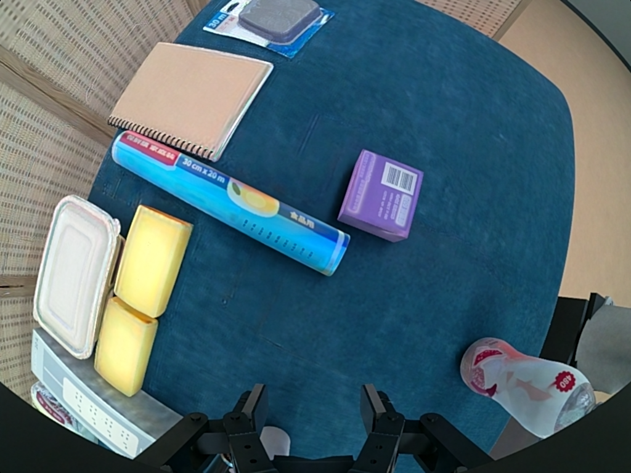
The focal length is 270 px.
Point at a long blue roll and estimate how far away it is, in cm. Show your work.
Pixel: (207, 191)
Edge pixels: (218, 219), (237, 180)
Size in the image = √((237 - 218)² + (219 - 180)²) = 43 px
Physical size ≈ 4.3 cm
Depth = focal length × physical size / size in the image = 270 × 4.3 / 43 = 27.0 cm
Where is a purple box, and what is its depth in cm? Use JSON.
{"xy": [364, 205], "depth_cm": 25.0}
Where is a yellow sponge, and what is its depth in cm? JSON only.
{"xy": [135, 284], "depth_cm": 24.6}
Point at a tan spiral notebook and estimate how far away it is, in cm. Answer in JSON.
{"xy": [201, 119], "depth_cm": 29.2}
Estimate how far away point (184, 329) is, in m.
0.278
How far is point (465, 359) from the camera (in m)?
0.262
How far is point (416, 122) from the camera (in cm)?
30.7
